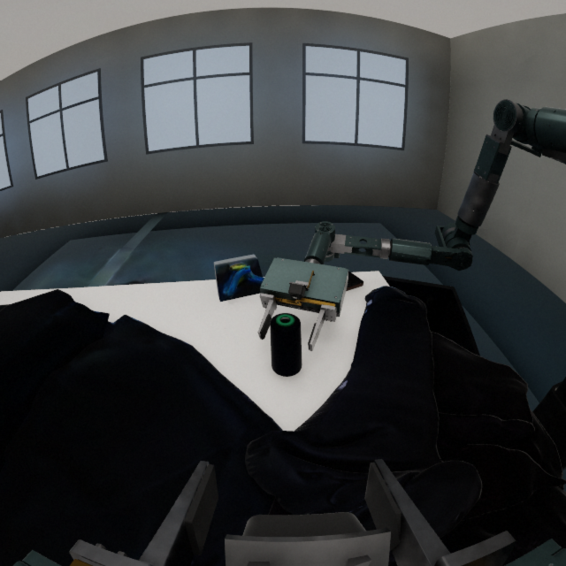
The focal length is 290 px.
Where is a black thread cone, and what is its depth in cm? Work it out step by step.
Pixel: (286, 366)
Edge pixels: (270, 345), (301, 344)
Span in the image = √((301 - 270)² + (345 - 344)²) = 31 px
Real span ≈ 5.0 cm
Depth = focal length · real span / span in the image = 290 · 5.0 / 31 = 46.8 cm
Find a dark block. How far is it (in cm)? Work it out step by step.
Pixel: (246, 277)
Edge pixels: (215, 282), (261, 272)
Span in the image = √((261 - 215)² + (282 - 272)²) = 47 px
Real span ≈ 11.7 cm
Depth = focal length · real span / span in the image = 290 · 11.7 / 47 = 72.2 cm
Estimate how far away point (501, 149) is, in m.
0.427
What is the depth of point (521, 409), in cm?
29.8
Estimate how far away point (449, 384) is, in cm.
38.4
